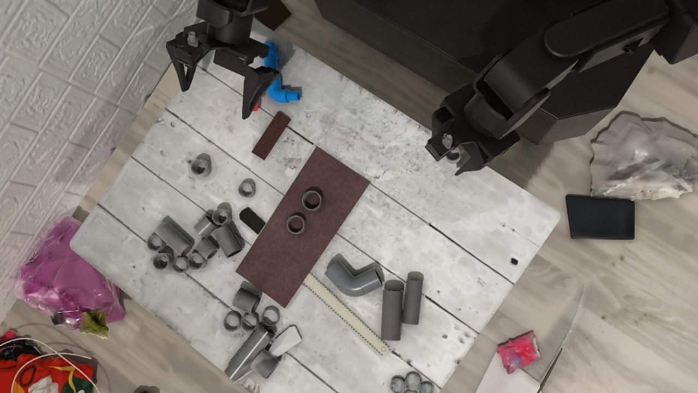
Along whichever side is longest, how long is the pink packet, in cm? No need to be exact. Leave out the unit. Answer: 7
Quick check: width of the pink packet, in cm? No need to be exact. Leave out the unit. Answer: 5
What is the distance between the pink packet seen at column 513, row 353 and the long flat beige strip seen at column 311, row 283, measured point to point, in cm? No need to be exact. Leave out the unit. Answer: 44
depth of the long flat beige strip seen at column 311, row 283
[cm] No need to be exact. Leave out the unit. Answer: 93
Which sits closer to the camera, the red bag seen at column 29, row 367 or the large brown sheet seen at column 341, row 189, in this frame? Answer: large brown sheet
